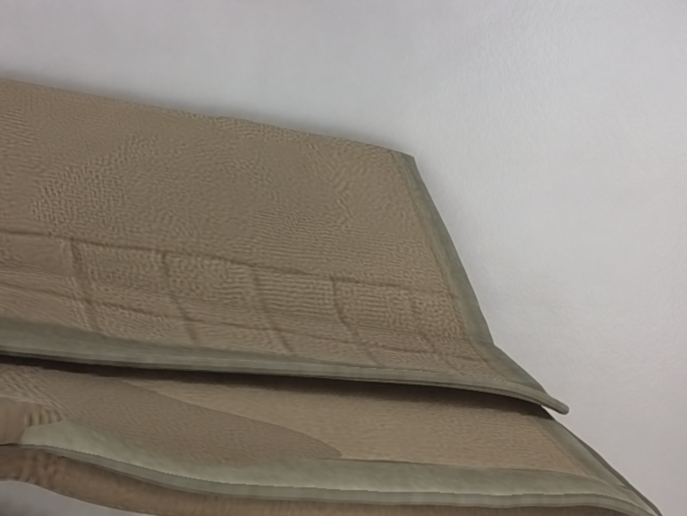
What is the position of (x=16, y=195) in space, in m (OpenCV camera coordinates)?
(-0.100, -0.019, 0.332)

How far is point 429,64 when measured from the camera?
1.518 ft

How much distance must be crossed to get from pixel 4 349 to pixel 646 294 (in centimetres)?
32.5

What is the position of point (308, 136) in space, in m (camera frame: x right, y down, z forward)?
(-0.014, -0.047, 0.420)

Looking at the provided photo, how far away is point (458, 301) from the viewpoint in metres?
0.382

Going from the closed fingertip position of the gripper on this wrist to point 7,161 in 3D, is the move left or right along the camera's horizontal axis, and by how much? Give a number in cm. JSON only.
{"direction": "left", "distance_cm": 3.0}

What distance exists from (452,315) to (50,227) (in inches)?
5.41

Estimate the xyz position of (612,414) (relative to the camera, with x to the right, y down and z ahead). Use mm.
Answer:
(118, 68, 481)

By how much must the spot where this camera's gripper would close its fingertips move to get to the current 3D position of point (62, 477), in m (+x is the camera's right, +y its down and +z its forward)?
(0.019, 0.015, 0.020)

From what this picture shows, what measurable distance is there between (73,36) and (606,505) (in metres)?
0.250

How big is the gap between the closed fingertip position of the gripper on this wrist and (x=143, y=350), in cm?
8.6

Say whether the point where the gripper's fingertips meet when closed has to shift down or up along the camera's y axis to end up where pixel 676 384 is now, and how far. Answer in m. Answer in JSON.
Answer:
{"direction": "down", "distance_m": 0.028}

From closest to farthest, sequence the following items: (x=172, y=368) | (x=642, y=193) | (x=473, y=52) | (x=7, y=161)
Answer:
(x=172, y=368) → (x=7, y=161) → (x=473, y=52) → (x=642, y=193)

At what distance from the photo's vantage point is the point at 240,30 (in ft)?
1.400

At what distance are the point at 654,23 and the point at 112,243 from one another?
306 millimetres

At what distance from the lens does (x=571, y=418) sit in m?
0.472

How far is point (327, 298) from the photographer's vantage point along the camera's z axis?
35.4 cm

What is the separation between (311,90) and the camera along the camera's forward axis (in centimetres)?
43.7

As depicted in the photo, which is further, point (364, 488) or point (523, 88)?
point (523, 88)

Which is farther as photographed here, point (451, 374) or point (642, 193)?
point (642, 193)

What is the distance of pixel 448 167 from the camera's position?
46.0 cm

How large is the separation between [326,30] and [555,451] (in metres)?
0.211

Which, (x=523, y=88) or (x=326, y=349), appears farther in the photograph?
(x=523, y=88)

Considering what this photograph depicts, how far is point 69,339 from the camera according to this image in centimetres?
27.3

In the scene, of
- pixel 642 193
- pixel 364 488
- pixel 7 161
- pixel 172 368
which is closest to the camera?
pixel 364 488

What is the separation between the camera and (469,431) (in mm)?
302

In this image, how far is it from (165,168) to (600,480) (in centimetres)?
17.6
